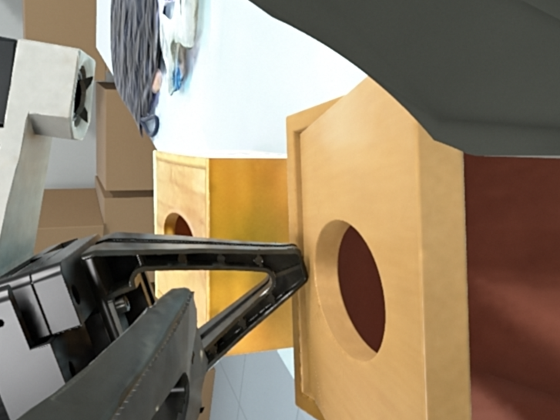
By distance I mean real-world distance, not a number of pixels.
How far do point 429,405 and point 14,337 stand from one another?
5.08 inches

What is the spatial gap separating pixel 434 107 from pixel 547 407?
0.233 meters

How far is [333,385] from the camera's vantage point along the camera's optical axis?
0.199 m

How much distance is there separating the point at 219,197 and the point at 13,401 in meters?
0.197

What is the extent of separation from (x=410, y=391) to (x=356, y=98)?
72mm

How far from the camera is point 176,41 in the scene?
2.320ft

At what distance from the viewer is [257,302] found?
236mm

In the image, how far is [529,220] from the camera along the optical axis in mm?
240

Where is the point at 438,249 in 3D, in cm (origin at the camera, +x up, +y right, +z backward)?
(-0.7, 2.8, -11.2)

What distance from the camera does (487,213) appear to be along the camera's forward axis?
26.3 cm

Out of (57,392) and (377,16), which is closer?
(377,16)

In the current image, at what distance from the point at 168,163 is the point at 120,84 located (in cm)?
73.6

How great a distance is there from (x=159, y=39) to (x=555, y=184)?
692 millimetres

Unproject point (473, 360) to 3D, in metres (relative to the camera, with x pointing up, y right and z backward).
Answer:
(-0.066, 0.085, -0.274)

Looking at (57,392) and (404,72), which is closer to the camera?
(404,72)

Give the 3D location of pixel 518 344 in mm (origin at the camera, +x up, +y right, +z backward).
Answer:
(-54, 95, -248)

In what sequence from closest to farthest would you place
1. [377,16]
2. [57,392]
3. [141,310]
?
[377,16] → [57,392] → [141,310]

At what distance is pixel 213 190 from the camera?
1.215ft

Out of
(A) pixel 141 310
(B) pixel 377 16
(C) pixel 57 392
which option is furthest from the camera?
(A) pixel 141 310

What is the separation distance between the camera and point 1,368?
18.9 centimetres

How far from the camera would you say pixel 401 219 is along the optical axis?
121 mm

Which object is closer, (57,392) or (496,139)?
(496,139)

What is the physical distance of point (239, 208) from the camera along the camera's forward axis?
37.7cm
